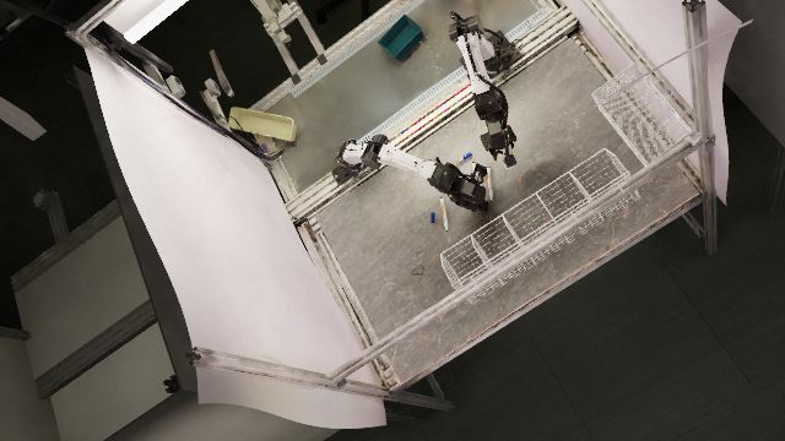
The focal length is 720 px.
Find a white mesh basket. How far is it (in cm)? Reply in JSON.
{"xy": [659, 94], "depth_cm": 191.8}
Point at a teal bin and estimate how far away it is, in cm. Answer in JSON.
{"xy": [400, 36], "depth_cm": 276.3}
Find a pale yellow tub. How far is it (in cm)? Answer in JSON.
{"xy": [283, 124], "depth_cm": 286.2}
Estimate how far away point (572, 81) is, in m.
2.44
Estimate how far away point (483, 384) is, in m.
3.02
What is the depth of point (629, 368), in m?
2.82
